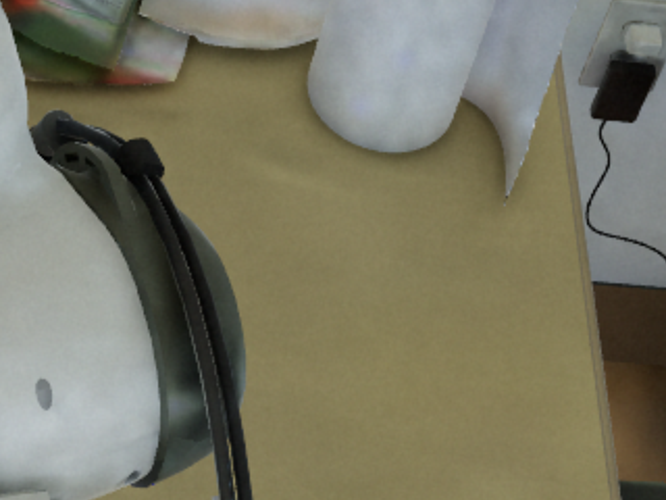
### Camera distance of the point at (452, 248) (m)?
about 2.12 meters

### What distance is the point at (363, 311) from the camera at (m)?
about 2.07 meters

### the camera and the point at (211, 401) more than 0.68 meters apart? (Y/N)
Y

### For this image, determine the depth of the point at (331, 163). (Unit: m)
about 2.14 meters

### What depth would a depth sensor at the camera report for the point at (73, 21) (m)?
about 2.14 meters

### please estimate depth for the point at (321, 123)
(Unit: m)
about 2.16 meters

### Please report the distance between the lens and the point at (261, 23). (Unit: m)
about 2.17 meters

